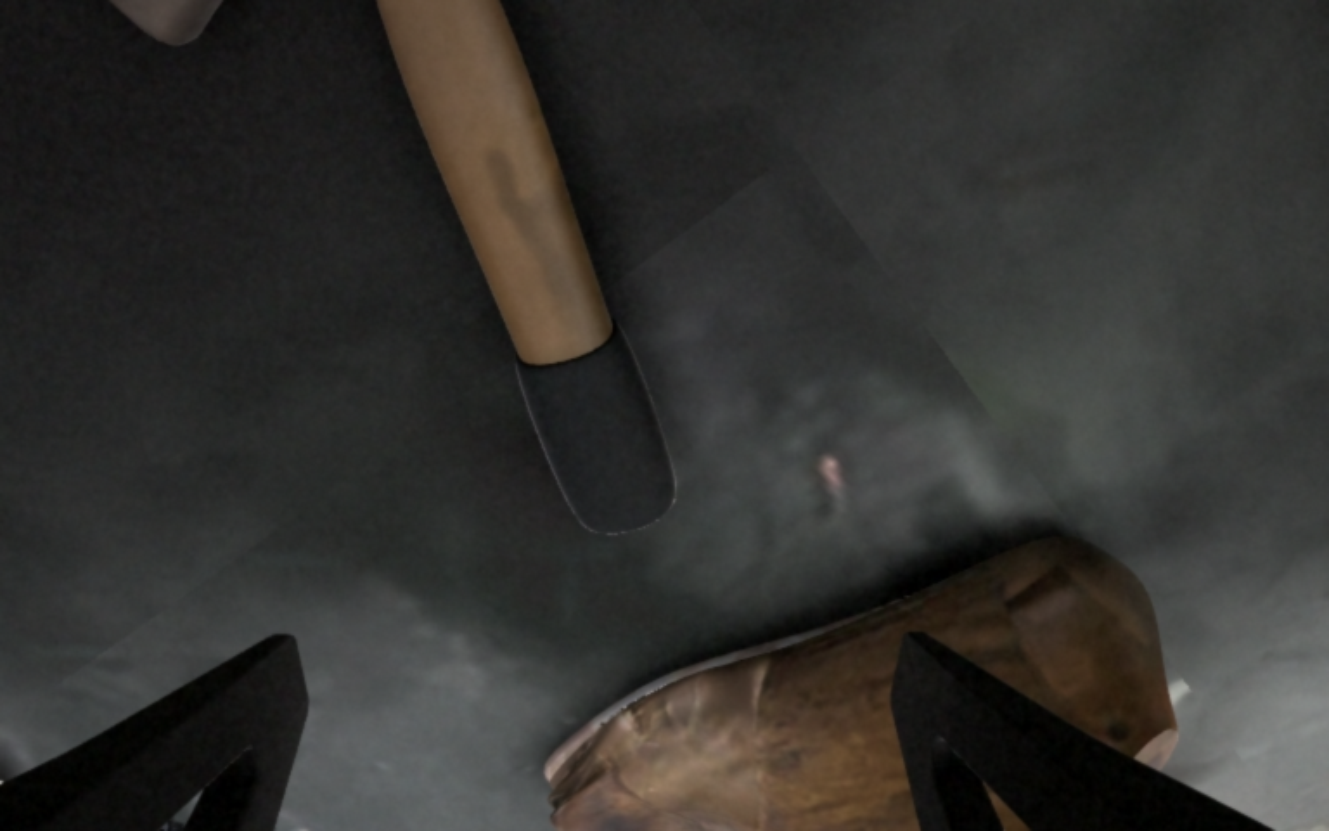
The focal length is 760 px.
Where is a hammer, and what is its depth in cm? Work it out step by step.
Location: (578, 340)
Endpoints: (484, 274), (583, 236)
Apparent span = √((583 − 484)² + (274 − 236)²) = 106 px
Physical span ≈ 2.6 cm
Depth = focal length × physical span ÷ apparent span = 760 × 2.6 ÷ 106 = 18.6 cm
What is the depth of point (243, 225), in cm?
19.6
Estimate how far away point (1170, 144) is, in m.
0.199
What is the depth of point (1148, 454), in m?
0.259
